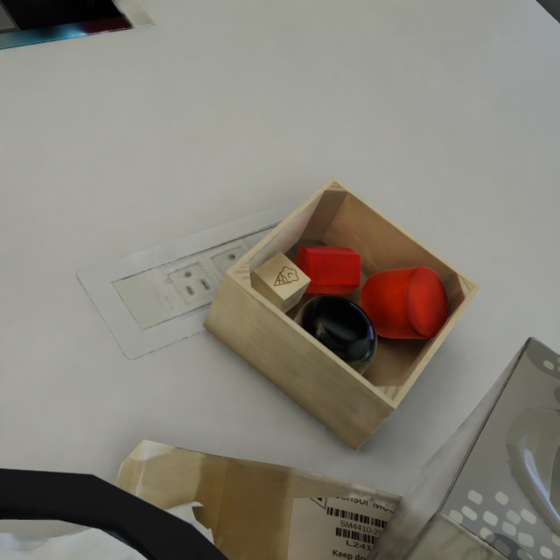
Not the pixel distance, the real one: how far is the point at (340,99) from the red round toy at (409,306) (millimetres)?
275mm.

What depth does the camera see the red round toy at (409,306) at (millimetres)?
502mm.

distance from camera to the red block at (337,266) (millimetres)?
535mm.

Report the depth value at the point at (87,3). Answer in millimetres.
673mm.

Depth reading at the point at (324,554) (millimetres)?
390mm.

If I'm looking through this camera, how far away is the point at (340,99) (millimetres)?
703mm.

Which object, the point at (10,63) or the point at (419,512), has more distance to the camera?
The point at (10,63).

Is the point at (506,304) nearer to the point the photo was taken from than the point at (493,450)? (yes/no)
No.

